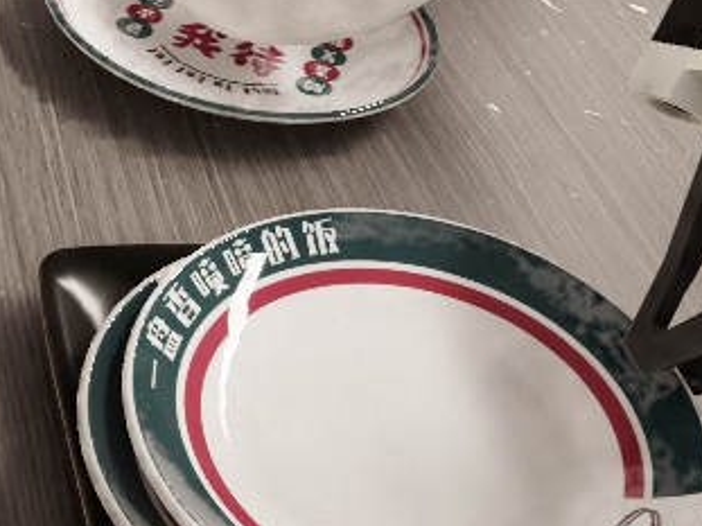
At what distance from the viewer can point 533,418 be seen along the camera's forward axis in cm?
46.4

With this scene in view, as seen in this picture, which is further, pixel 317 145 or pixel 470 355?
pixel 317 145

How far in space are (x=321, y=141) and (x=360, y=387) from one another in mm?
187

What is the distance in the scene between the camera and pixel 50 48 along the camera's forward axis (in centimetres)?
61.8

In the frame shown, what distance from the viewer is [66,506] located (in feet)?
1.360

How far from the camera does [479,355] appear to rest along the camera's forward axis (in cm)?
48.4

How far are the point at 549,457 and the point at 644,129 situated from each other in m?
0.293

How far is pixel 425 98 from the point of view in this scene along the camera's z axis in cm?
66.7

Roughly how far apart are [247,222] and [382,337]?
10.2 centimetres

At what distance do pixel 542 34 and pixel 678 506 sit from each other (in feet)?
1.262

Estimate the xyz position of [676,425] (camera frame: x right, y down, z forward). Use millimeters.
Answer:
(113, 57, 454)

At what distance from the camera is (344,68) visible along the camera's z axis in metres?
0.657

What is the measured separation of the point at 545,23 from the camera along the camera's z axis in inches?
29.94

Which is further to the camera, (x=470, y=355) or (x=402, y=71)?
(x=402, y=71)

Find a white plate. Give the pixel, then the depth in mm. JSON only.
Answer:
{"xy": [387, 366], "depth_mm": 470}

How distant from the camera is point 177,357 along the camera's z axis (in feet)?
1.437

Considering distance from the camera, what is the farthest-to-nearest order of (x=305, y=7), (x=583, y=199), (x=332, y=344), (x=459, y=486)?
(x=583, y=199) → (x=305, y=7) → (x=332, y=344) → (x=459, y=486)

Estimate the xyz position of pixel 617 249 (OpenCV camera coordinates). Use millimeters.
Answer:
(123, -6, 607)
